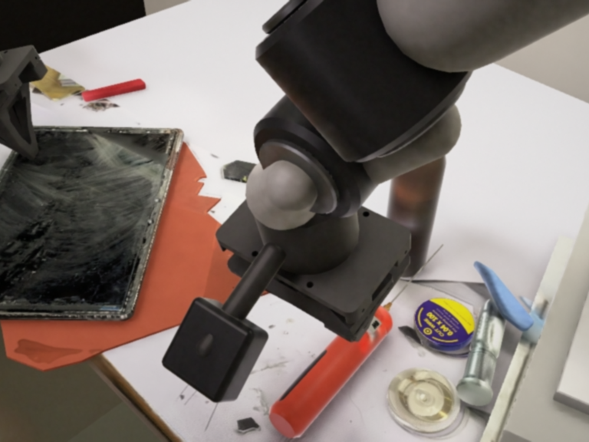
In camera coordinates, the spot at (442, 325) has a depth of 529 mm.
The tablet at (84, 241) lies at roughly 600 mm from the camera.
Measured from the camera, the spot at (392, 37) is 209 mm away.
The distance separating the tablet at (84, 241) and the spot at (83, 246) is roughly 7 mm.
